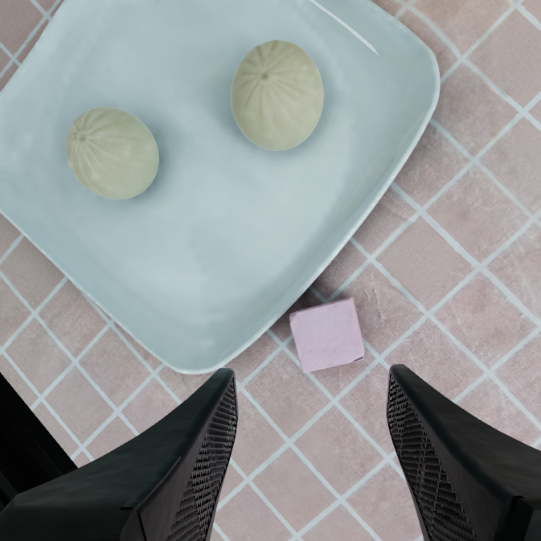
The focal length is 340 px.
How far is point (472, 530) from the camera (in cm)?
6.4
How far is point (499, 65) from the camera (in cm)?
19.6
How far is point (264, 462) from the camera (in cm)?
22.2
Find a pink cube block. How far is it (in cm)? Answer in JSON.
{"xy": [333, 332], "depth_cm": 17.8}
